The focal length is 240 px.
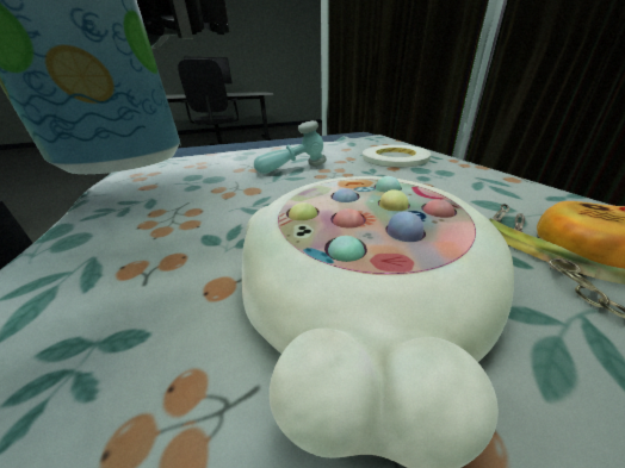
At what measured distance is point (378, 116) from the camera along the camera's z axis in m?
0.844

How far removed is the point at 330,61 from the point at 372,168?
652mm

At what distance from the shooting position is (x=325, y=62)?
828 mm

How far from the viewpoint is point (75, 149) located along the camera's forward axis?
0.107m

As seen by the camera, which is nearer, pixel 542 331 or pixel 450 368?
pixel 450 368

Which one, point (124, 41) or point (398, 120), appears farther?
point (398, 120)

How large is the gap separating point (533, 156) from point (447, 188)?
54.6 cm

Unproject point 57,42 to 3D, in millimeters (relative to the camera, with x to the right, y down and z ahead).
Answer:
(-90, -70, 89)

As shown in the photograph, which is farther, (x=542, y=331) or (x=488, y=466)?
(x=542, y=331)

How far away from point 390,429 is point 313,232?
0.341 ft

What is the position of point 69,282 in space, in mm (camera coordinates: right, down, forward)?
(-183, 35, 204)

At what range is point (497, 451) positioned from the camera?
0.101m

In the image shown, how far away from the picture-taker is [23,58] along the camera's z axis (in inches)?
3.54

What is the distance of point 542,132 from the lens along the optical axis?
23.23 inches

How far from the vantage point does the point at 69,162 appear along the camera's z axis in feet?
0.362

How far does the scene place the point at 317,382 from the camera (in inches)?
3.04

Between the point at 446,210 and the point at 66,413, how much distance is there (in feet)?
0.774
